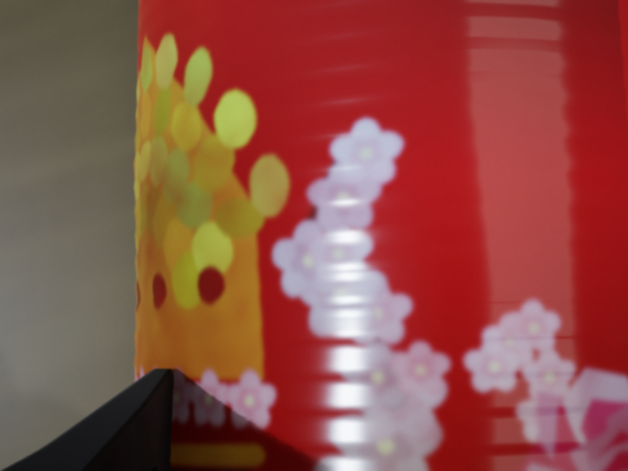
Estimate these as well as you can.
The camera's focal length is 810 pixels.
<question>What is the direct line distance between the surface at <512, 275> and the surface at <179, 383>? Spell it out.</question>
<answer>Two inches.</answer>
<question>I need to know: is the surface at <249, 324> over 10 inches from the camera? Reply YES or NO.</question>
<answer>NO.</answer>
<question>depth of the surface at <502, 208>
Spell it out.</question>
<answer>Four inches.</answer>
